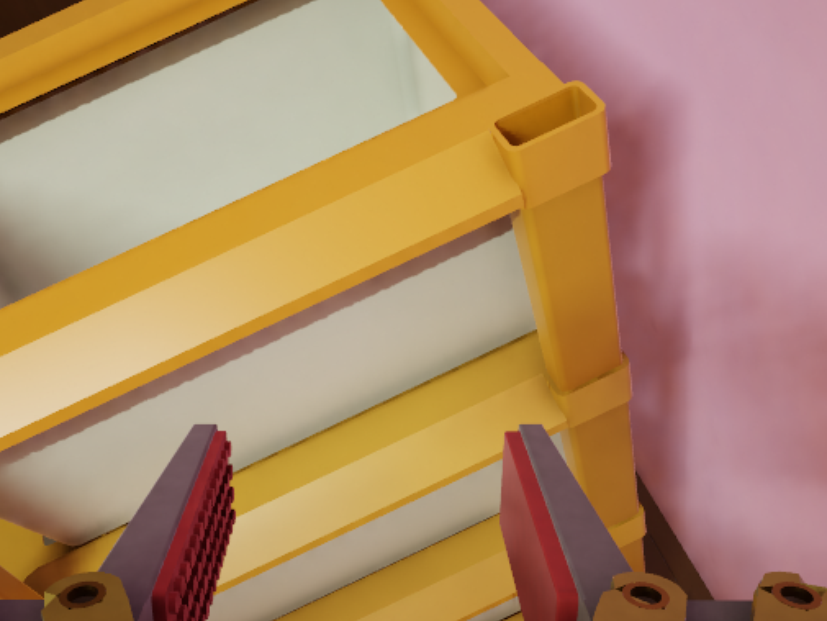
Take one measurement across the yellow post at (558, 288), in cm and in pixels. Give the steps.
True size: about 3.5 cm
Opposite edges: (529, 296), (613, 276)
Apparent size = sqrt((613 - 529)^2 + (296 - 276)^2) = 86 px
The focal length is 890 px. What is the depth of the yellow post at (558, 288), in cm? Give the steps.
Depth = focal length * true size / apparent size = 890 * 3.5 / 86 = 36.2 cm
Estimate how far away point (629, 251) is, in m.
0.531
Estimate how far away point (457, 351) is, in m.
0.437
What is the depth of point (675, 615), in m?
0.113
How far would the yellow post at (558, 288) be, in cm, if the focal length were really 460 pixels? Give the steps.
Depth = focal length * true size / apparent size = 460 * 3.5 / 86 = 18.7 cm
